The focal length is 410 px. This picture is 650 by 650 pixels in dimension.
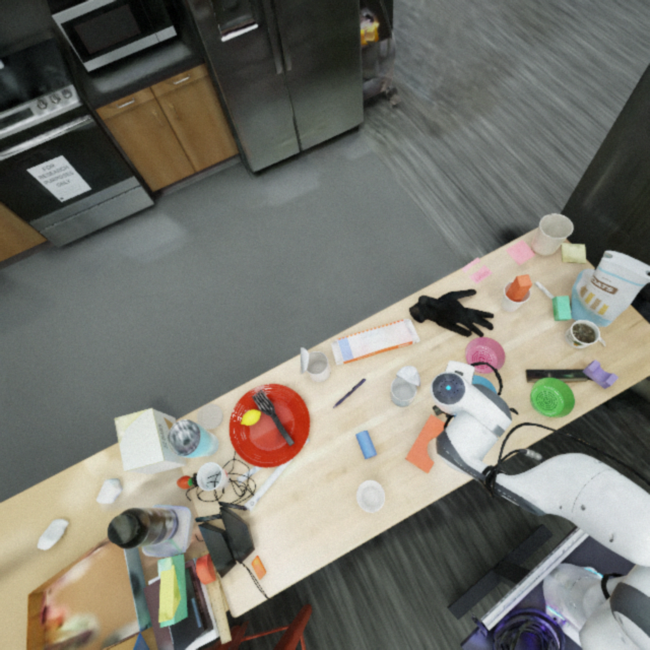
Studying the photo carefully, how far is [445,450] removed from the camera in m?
0.869

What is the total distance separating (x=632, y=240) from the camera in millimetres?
1525

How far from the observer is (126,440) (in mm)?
1200

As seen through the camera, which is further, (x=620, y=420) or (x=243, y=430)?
(x=620, y=420)

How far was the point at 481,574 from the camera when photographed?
1.942 m

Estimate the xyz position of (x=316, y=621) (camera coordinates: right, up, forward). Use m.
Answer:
(-0.041, -1.389, 1.938)

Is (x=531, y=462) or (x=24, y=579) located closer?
(x=24, y=579)

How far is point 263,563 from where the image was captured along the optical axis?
1.171 meters

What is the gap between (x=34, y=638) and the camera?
3.681ft

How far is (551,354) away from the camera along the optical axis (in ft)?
4.279

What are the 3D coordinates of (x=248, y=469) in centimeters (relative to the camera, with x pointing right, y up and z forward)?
(-23.7, -44.7, 127.7)

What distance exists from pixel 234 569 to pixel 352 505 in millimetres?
380

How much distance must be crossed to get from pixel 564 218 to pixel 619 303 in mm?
351

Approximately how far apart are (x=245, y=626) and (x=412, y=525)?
90.5 centimetres

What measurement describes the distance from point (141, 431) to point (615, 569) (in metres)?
1.388

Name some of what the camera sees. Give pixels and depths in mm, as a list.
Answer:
- black glove (425, 308): 1397 mm
- red plate (261, 437): 1309 mm

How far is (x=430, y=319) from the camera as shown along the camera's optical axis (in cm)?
139.3

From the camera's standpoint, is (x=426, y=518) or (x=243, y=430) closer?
(x=243, y=430)
